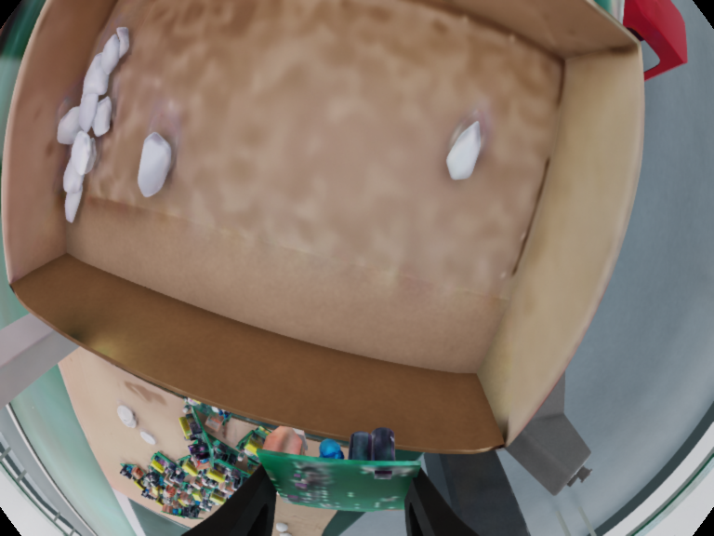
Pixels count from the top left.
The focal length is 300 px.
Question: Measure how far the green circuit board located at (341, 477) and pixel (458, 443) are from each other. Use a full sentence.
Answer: The distance of the green circuit board located at (341, 477) from pixel (458, 443) is about 98 millimeters.

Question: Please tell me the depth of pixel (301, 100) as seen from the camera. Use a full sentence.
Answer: The estimated depth of pixel (301, 100) from the camera is 149 millimeters.

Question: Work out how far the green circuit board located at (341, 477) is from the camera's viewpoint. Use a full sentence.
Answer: The distance between the lens and the green circuit board located at (341, 477) is 75 millimeters.

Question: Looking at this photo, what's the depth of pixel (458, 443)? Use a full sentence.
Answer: Pixel (458, 443) appears at a camera distance of 142 millimeters.

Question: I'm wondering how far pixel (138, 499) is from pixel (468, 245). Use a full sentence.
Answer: Pixel (138, 499) lies at a distance from pixel (468, 245) of about 622 millimeters.

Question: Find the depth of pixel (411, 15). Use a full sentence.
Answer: The camera sees pixel (411, 15) at a depth of 131 millimeters.

